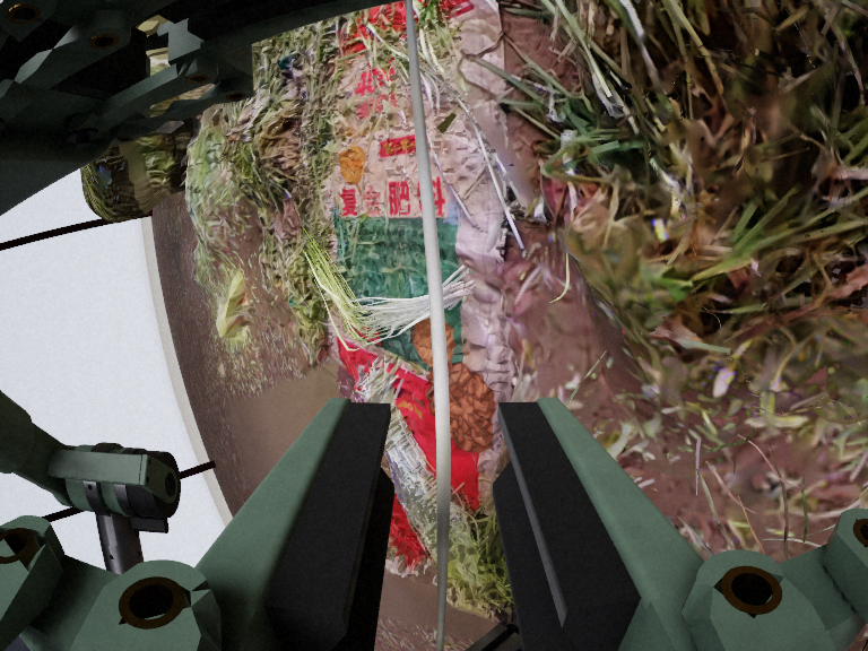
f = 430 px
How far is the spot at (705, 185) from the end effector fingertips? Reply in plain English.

Around 31.8 cm, I'd say.

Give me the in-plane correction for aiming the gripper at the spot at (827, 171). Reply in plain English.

Move 25.8 cm right and 9.9 cm up to align with the spot at (827, 171).

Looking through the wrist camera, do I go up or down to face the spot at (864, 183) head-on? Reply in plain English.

Up, in the camera frame.

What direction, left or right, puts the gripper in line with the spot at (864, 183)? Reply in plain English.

Right, no doubt.

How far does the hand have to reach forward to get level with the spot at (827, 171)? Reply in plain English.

The spot at (827, 171) is 13.4 cm ahead.

